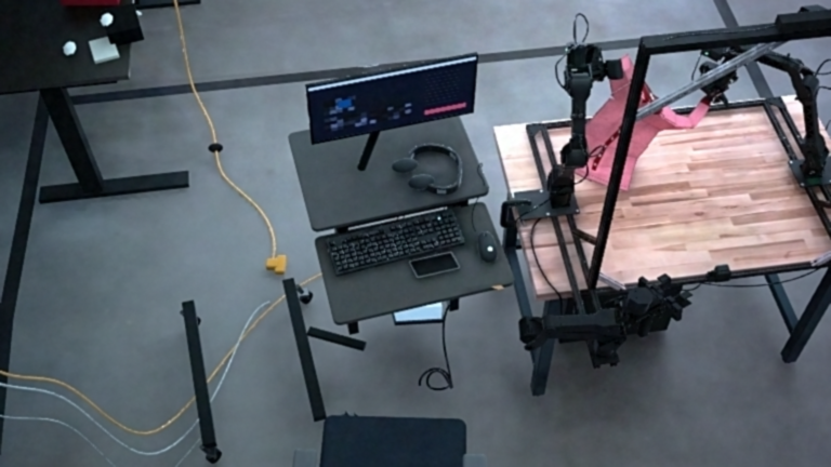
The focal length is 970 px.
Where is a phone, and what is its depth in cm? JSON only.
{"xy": [418, 268], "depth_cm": 316.5}
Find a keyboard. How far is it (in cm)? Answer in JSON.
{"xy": [361, 249], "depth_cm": 319.5}
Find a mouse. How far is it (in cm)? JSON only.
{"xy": [484, 252], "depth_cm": 317.4}
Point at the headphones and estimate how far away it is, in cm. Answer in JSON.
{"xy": [403, 165], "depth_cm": 328.0}
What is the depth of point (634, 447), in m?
3.741
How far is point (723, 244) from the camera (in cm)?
330.7
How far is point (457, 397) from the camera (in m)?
3.879
